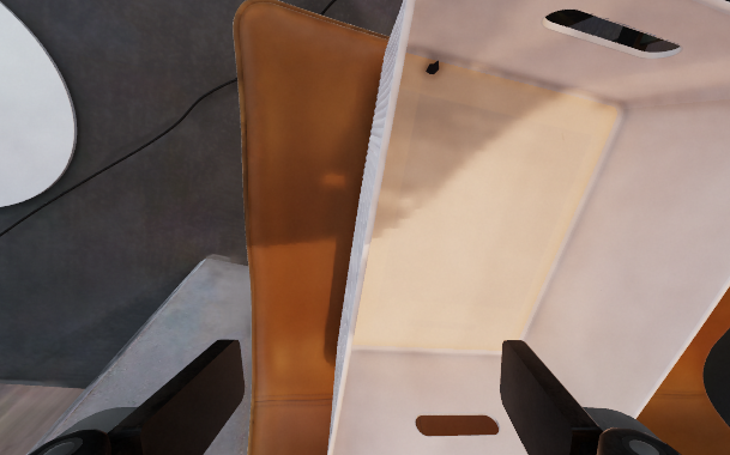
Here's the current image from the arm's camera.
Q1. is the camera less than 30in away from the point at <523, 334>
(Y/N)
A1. Y.

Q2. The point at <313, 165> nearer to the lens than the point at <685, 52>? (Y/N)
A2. N.

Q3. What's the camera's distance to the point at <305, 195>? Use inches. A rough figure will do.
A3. 12

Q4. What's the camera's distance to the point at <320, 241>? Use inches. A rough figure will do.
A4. 13

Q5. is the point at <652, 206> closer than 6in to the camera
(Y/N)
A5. N.

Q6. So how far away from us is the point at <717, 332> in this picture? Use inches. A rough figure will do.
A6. 19

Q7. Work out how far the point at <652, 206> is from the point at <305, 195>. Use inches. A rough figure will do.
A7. 14

